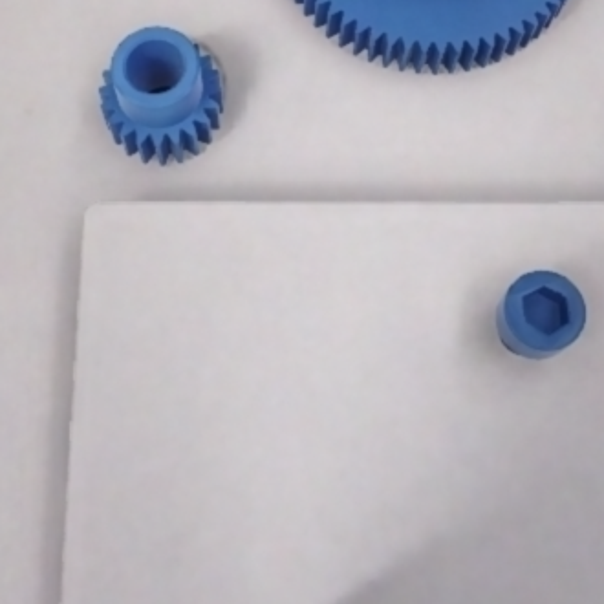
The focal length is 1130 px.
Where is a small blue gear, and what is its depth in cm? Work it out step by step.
Position in the image: (163, 118)
Edges: (102, 103), (221, 88)
Span in pixels = √((221 - 102)² + (103 - 88)²) = 120 px
True span ≈ 2.2 cm
Depth = focal length × true span / span in pixels = 1130 × 2.2 / 120 = 20.7 cm
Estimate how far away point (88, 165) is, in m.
0.214
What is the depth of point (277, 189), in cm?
21.3
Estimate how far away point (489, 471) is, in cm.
18.3
